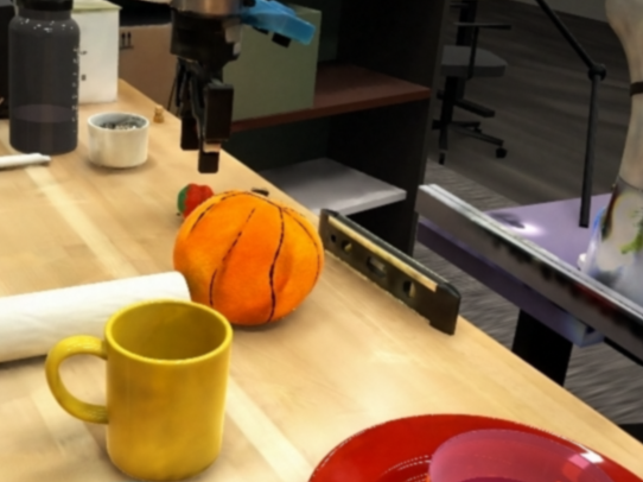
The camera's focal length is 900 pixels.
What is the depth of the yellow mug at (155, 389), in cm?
60.2
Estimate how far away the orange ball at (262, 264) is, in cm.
83.1
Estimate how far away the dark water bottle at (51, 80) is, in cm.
115.4
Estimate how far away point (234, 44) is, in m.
0.935
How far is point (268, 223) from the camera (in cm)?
79.3
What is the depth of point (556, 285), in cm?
105.9
